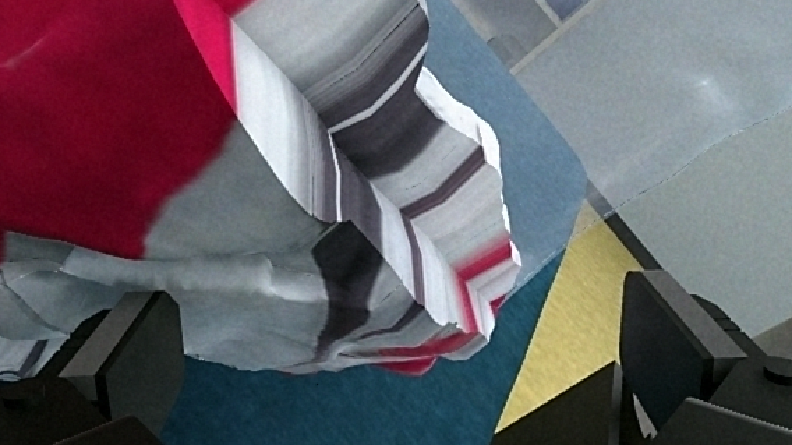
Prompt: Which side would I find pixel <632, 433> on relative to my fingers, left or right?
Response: Right, judging by the image.

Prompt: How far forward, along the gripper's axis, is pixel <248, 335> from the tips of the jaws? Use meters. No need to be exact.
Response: Roughly 0.02 meters.

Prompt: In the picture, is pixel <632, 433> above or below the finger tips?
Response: In the picture, pixel <632, 433> is below the finger tips.

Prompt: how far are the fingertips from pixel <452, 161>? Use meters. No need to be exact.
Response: About 0.04 meters.

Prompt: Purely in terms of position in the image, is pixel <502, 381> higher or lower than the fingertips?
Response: Pixel <502, 381> is lower in the image.

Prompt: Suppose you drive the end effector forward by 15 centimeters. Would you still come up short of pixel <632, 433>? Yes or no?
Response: yes

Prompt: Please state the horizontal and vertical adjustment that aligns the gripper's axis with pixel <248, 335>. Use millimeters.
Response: Shift 36 millimeters left and 17 millimeters down.

